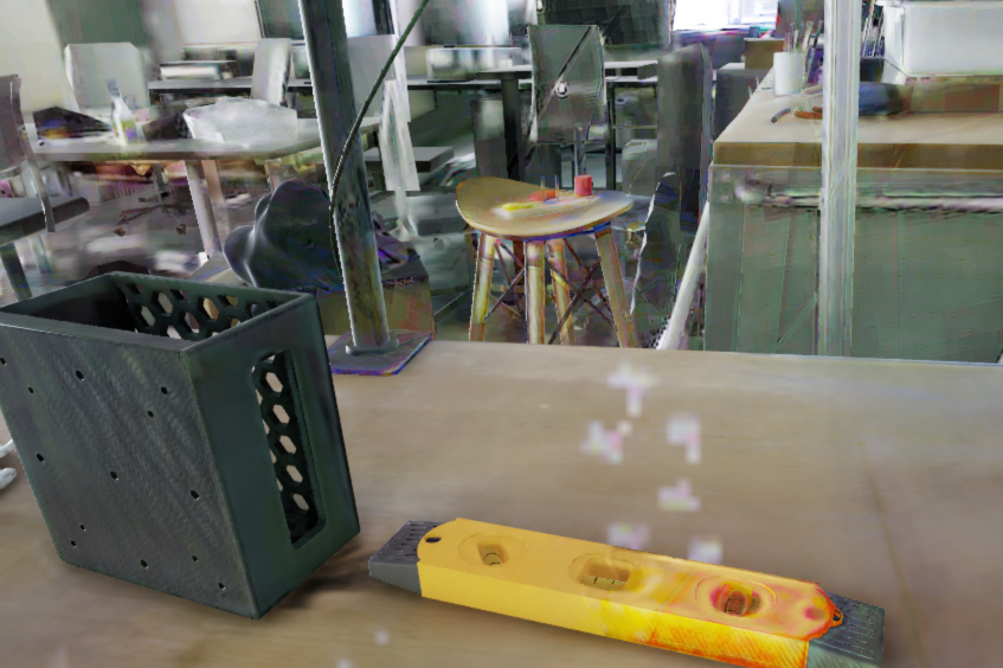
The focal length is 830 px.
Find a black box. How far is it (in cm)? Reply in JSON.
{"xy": [213, 519], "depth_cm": 36.3}
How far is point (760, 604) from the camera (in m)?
0.355
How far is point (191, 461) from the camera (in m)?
0.351
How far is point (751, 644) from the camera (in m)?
0.342
